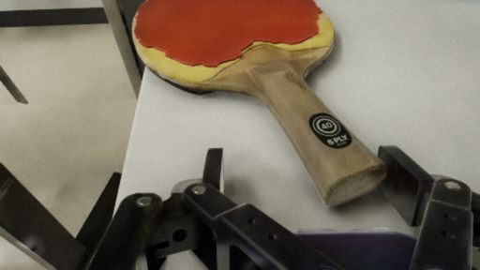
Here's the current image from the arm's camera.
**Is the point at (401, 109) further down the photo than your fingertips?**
No.

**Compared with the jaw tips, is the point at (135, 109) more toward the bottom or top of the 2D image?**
The point at (135, 109) is closer to the top edge than the jaw tips.

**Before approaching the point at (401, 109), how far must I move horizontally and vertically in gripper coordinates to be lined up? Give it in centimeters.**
It's 7.1 centimeters to the right and 1.6 centimeters up in the gripper's frame.

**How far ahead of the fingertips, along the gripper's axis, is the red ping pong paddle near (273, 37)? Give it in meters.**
Approximately 0.085 meters.

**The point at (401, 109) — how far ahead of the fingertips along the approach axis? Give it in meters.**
Estimated 0.035 meters.

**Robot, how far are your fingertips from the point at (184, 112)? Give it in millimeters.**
Around 75 millimeters, I'd say.

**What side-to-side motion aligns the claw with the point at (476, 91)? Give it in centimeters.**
It comes to 12.5 centimeters to the right.

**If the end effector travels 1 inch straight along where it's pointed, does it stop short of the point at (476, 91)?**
Yes.

